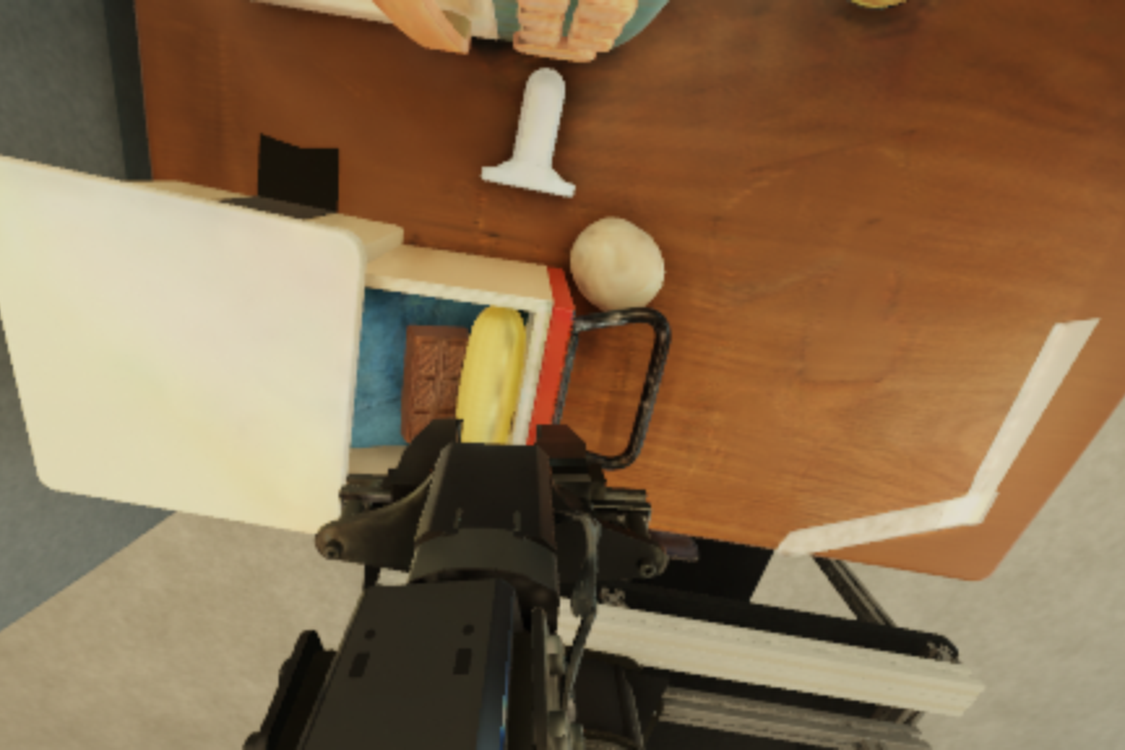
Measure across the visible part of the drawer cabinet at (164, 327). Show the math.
Actual size ~ 16.1 cm
Edges: (135, 502), (189, 182)
Size in pixels = sqrt((189 - 135)**2 + (502 - 182)**2) = 325 px
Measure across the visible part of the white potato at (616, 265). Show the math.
Actual size ~ 5.2 cm
Edges: (582, 231), (650, 300)
Size in pixels = sqrt((650 - 582)**2 + (300 - 231)**2) = 97 px
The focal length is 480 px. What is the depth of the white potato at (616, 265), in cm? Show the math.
Depth = focal length * actual size / size in pixels = 480 * 5.2 / 97 = 25.7 cm
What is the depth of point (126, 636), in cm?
139.3
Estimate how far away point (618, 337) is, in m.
0.297
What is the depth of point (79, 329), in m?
0.201
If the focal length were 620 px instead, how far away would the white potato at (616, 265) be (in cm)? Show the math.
Depth = focal length * actual size / size in pixels = 620 * 5.2 / 97 = 33.2 cm
